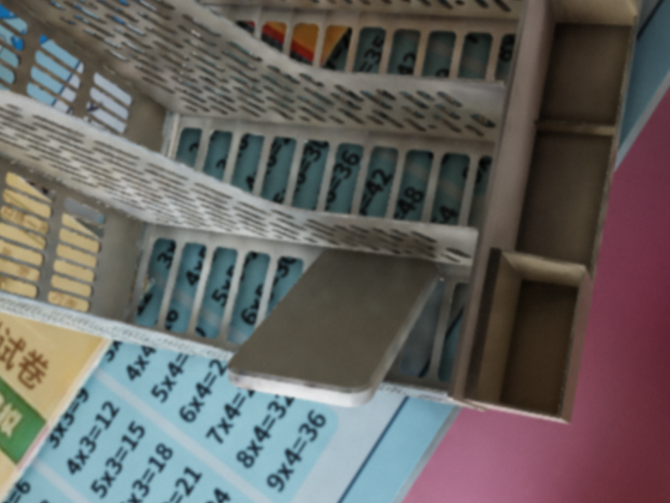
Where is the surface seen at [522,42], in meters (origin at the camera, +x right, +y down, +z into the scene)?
(0.097, -0.107, 0.474)

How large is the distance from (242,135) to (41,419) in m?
0.240

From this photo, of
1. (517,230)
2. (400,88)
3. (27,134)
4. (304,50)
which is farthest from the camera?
(304,50)

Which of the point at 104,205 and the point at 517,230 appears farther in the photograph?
the point at 104,205

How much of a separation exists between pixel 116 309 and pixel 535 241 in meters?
0.274

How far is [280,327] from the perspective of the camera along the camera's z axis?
0.485 m

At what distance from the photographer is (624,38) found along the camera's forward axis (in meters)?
0.549

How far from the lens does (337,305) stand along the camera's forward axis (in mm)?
505

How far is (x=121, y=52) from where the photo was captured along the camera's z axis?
538 millimetres

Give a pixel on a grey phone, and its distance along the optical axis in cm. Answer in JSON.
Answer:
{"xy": [348, 341], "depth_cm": 46.9}

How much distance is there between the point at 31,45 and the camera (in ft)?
1.658

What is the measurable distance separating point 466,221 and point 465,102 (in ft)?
0.271

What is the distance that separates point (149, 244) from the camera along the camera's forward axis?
24.70 inches

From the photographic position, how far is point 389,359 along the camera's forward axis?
45.9 cm

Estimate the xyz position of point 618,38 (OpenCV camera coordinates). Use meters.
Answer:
(0.170, -0.127, 0.550)

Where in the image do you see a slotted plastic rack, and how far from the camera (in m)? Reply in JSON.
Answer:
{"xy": [513, 265], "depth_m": 0.504}

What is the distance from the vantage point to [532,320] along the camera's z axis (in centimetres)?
53.3

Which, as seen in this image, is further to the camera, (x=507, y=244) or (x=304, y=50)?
(x=304, y=50)

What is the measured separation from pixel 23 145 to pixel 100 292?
0.143 metres
